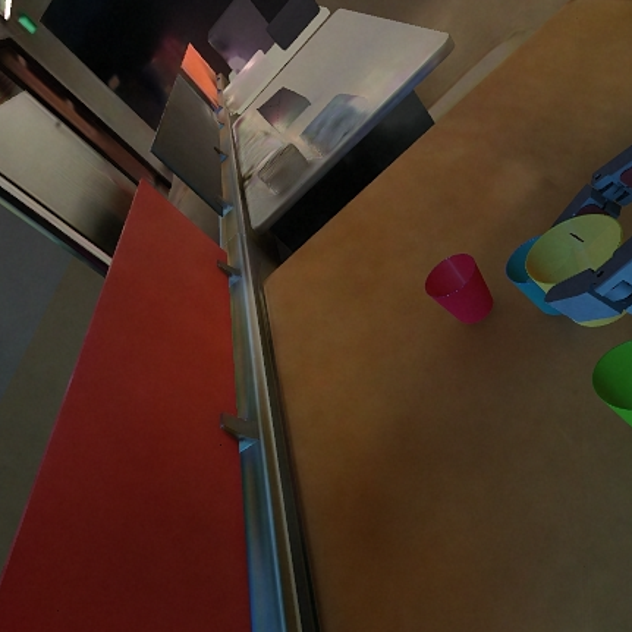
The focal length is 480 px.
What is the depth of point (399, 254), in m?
0.955
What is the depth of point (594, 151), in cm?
73.8
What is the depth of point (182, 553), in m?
0.599
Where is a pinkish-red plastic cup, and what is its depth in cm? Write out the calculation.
Location: (461, 295)
Edge pixels: (442, 261), (473, 322)
Span in the image = √((473 − 442)² + (322 − 261)²) = 68 px
Real span ≈ 10.2 cm
Distance from the camera = focal length × real span / span in the image = 480 × 10.2 / 68 = 72.0 cm
